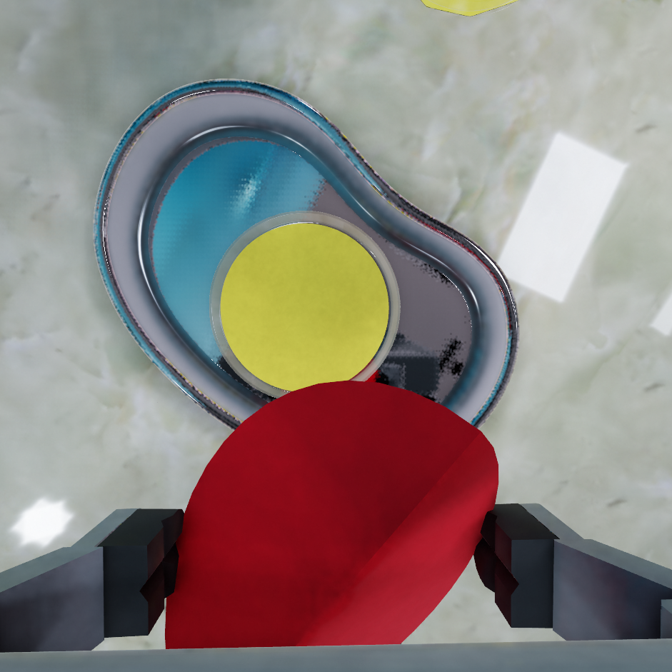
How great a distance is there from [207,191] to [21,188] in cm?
8.8

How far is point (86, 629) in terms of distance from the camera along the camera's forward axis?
0.203 ft

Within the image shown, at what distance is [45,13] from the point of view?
0.520 ft

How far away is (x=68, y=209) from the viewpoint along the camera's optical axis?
163 millimetres

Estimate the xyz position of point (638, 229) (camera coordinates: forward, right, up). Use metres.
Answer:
(0.170, 0.149, 0.052)

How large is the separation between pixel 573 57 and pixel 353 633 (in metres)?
0.242

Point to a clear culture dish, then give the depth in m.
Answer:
(240,246), 0.154 m

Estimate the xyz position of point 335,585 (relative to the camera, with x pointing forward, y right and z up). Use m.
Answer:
(0.063, 0.000, -0.046)

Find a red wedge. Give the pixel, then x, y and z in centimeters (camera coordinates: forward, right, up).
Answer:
[380,520], at (6.3, 0.8, -3.4)

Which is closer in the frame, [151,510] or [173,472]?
[151,510]

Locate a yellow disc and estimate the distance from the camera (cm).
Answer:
(289, 316), 16.1 cm

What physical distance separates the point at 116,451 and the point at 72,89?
0.173m

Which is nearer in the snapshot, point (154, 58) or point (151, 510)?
point (151, 510)

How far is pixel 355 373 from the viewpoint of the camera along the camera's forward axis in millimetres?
163

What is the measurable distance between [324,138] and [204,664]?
0.532ft

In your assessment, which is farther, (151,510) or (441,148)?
(441,148)

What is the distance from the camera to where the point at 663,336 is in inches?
6.81

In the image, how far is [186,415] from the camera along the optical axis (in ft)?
0.555

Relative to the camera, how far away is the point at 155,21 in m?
0.160

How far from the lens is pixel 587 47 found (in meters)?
0.165
